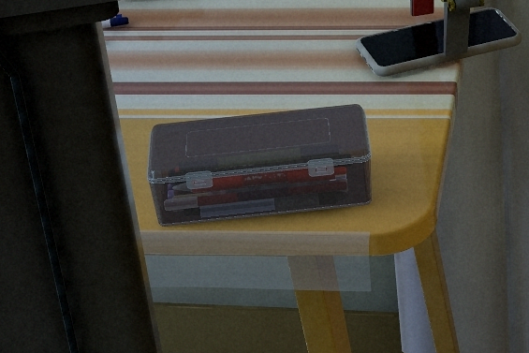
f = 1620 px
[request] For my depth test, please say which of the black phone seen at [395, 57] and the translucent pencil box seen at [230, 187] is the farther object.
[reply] The black phone.
